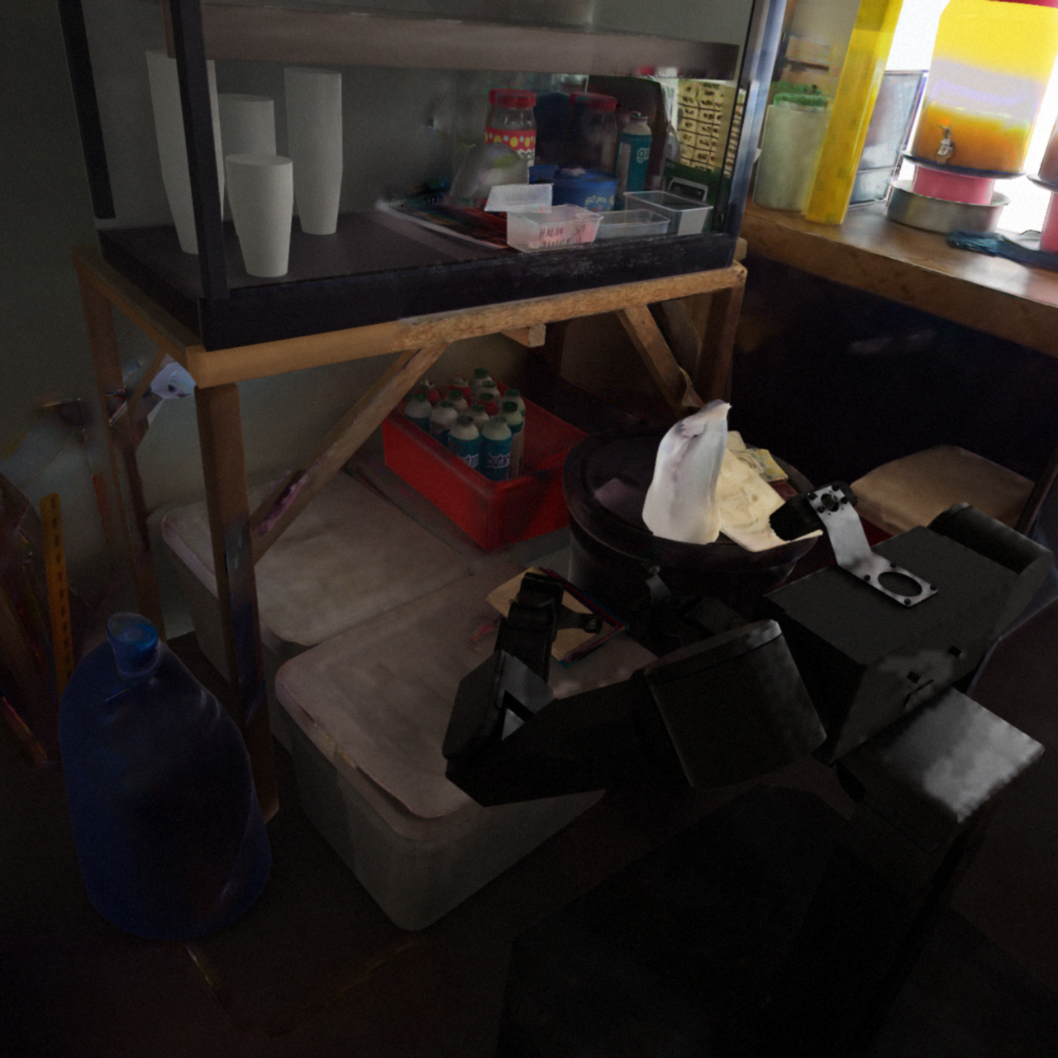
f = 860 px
[request] Please determine how far apart the tall yellow column at 856,99 and the dark blue water jug at 129,759 are.
[reply] ~2.01 metres
[request] Give me a length estimate for the dark blue water jug.
[reply] ~0.52 metres
[request] What's the camera's distance to the tall yellow column?
[reply] ~1.97 metres
[request] The dark blue water jug width?
[reply] ~0.27 metres
